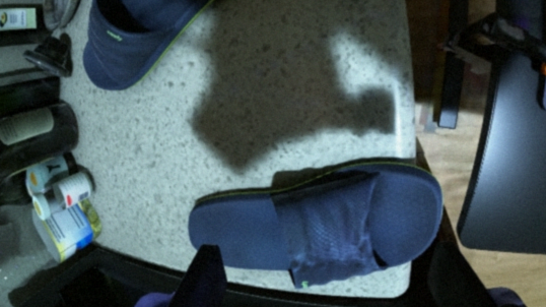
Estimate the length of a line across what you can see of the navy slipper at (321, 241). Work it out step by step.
Real size ≈ 9.2 cm
Opposite edges: (308, 180), (331, 281)
Size in pixels = √((331 − 308)² + (281 − 180)²) = 104 px
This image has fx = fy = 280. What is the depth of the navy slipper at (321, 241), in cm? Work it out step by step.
Distance from the camera = focal length × real size / size in pixels = 280 × 9.2 / 104 = 24.8 cm
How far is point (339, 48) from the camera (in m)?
0.221
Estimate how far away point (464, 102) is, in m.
0.973
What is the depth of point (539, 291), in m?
1.099
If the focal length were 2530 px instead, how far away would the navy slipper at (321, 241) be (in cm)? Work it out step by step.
Distance from the camera = focal length × real size / size in pixels = 2530 × 9.2 / 104 = 223.8 cm
